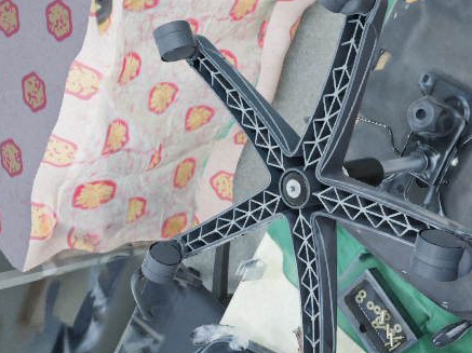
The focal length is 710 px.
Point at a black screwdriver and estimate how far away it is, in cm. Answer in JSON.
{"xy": [450, 336], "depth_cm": 131.5}
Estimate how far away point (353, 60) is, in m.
0.91
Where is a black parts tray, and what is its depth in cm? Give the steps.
Location: (378, 351)
Edges: (352, 280), (402, 352)
Apparent span = √((402 − 352)² + (352 − 280)²) = 88 px
Physical span ≈ 17.0 cm
Distance from the camera = focal length × physical span / apparent span = 710 × 17.0 / 88 = 137.2 cm
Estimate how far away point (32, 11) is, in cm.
187.4
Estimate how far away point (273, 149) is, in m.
1.01
